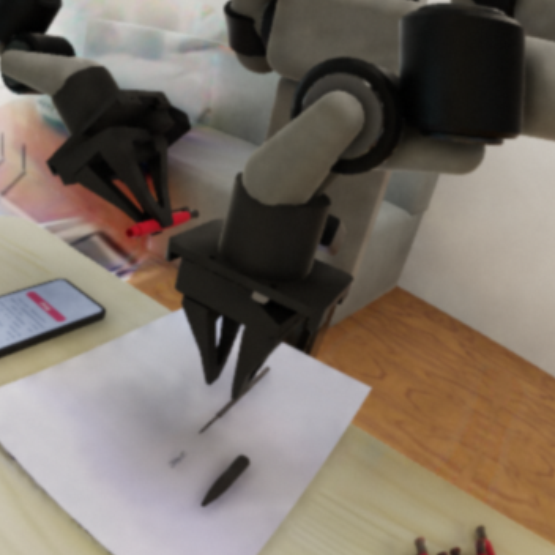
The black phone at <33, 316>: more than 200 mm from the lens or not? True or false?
True.

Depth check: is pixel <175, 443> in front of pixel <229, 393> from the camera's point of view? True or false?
True.

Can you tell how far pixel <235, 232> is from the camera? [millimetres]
About 288 mm.

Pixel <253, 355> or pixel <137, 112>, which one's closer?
Pixel <253, 355>.

